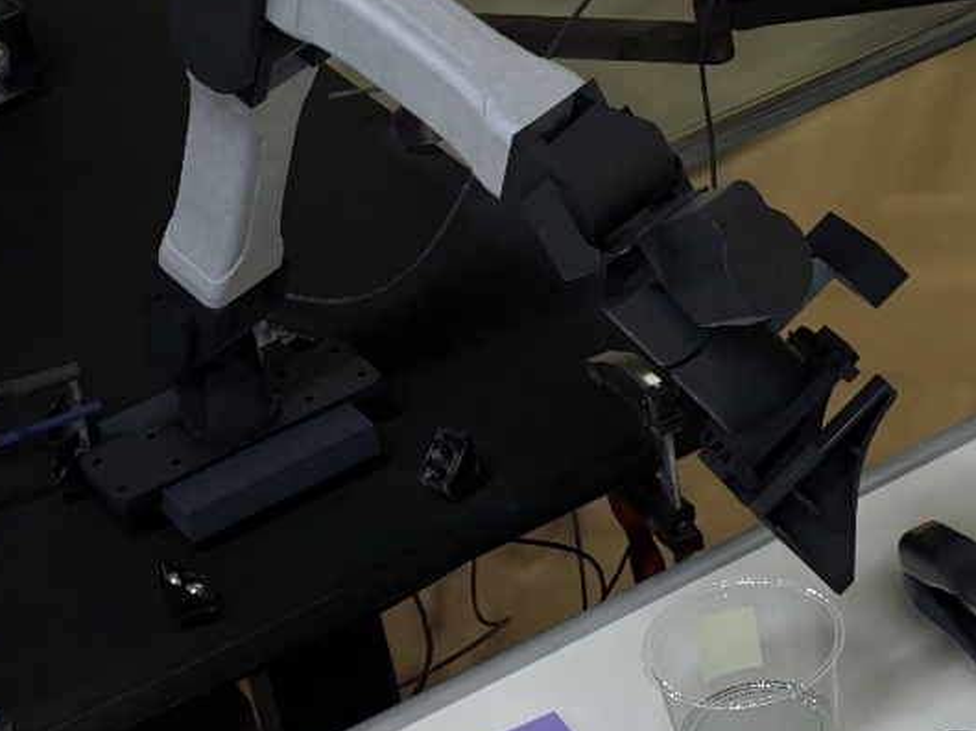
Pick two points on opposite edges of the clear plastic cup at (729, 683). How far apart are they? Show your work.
Real size: about 10.7 cm
Edge pixels: (651, 683), (837, 683)
Size in the image = 837 - 651 = 186 px
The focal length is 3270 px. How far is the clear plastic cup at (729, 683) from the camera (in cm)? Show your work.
Depth = focal length * real size / size in the image = 3270 * 10.7 / 186 = 188.1 cm
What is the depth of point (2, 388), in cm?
216.0
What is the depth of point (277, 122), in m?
1.924
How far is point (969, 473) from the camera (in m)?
2.099
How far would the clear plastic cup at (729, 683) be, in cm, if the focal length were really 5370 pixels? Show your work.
Depth = focal length * real size / size in the image = 5370 * 10.7 / 186 = 308.9 cm
